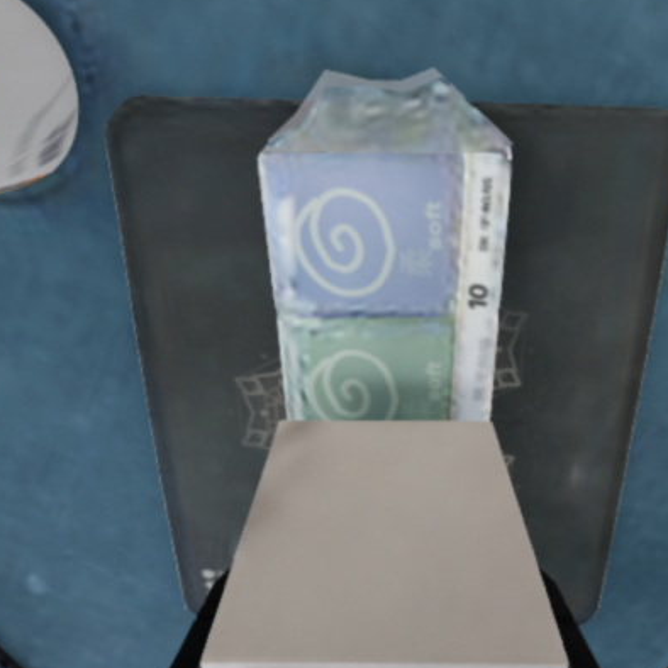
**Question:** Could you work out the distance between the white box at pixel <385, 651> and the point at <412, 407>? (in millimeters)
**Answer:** ~82 mm.

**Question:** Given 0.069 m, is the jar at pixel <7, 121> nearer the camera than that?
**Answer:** No.

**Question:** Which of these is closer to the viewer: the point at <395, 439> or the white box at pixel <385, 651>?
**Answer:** The white box at pixel <385, 651>.

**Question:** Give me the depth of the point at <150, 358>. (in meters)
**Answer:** ~0.222 m.

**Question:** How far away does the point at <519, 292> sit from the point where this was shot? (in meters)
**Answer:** ~0.182 m.

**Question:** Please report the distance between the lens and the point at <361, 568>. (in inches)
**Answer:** ~3.9 in.

